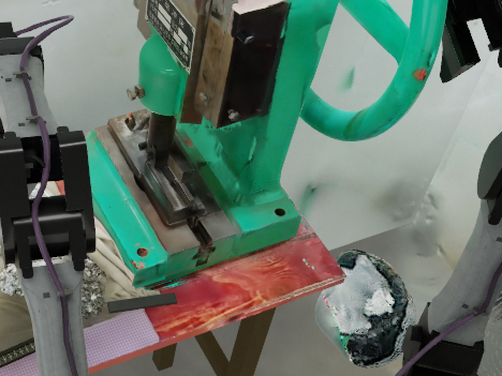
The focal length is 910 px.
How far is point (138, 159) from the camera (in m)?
1.29
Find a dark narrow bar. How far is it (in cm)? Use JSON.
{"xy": [18, 352], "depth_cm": 114.9}
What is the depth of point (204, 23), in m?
1.03
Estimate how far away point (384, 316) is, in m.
1.69
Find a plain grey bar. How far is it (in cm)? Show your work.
Location: (157, 302)
Edges: (108, 307), (175, 297)
Apparent size = √((175 − 108)² + (307 − 297)²) = 68 px
Real size ≈ 9.3 cm
Distance from the camera = focal length × real size / apparent size = 910 × 9.3 / 68 = 124.5 cm
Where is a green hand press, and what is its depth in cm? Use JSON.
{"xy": [227, 24], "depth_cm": 98.5}
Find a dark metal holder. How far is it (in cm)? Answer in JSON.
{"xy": [179, 205], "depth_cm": 123.0}
